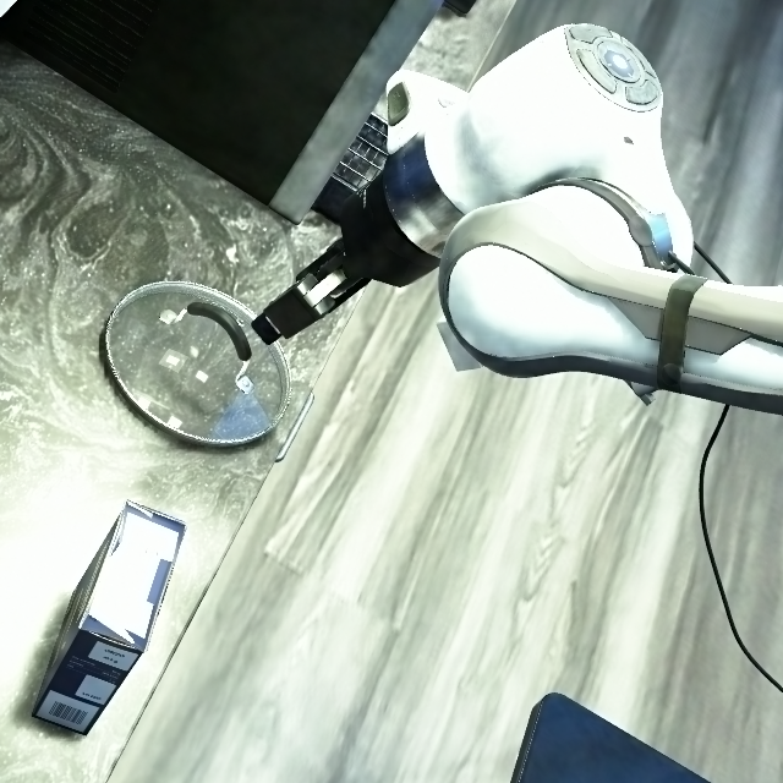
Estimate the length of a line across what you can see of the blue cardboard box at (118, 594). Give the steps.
Actual size ~ 16.6 cm
Edges: (72, 731), (148, 507)
Apparent size = sqrt((148 - 72)**2 + (731 - 507)**2) = 237 px
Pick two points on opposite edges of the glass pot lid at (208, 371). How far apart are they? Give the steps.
Actual size ~ 16.6 cm
Edges: (113, 308), (279, 419)
Apparent size = sqrt((279 - 113)**2 + (419 - 308)**2) = 200 px
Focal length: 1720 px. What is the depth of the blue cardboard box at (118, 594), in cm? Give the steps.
Depth = focal length * actual size / apparent size = 1720 * 16.6 / 237 = 120.5 cm
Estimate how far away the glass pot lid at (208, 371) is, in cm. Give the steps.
Depth = focal length * actual size / apparent size = 1720 * 16.6 / 200 = 142.8 cm
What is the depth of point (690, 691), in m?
2.726
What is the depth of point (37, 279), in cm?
142.8
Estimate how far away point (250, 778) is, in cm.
226.5
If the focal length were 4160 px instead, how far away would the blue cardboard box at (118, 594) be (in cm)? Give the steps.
Depth = focal length * actual size / apparent size = 4160 * 16.6 / 237 = 291.4 cm
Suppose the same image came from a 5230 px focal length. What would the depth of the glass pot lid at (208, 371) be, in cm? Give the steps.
Depth = focal length * actual size / apparent size = 5230 * 16.6 / 200 = 434.1 cm
